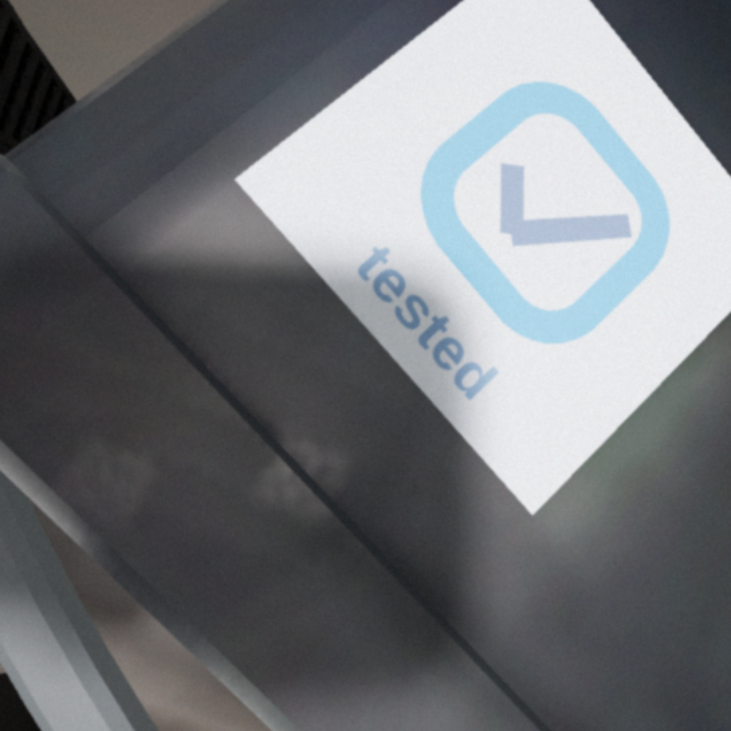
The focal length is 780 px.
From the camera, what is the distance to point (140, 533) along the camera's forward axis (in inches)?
3.38

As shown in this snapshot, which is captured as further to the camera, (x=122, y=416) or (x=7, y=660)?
(x=7, y=660)

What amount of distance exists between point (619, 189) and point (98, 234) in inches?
2.44

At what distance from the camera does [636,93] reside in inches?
3.95

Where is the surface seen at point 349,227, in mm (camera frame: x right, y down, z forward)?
(-2, -16, 93)

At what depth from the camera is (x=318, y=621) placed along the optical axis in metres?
0.088

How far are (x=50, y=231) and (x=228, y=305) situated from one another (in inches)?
0.75

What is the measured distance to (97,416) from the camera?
86 mm

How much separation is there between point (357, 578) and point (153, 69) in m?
0.064

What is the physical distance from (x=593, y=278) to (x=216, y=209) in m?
0.046

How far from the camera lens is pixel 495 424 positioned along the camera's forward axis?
0.094 metres

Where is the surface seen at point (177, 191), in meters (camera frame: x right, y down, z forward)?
(-0.020, -0.019, 0.092)

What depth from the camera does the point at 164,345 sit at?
88 mm

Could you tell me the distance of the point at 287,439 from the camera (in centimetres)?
9.1

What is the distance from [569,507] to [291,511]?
0.113ft

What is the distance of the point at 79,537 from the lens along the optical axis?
0.287 feet

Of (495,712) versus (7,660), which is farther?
(7,660)

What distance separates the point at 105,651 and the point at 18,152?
0.071 metres

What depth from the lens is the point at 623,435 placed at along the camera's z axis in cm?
9.7

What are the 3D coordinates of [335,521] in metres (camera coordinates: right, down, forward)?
(-0.003, 0.018, 0.089)
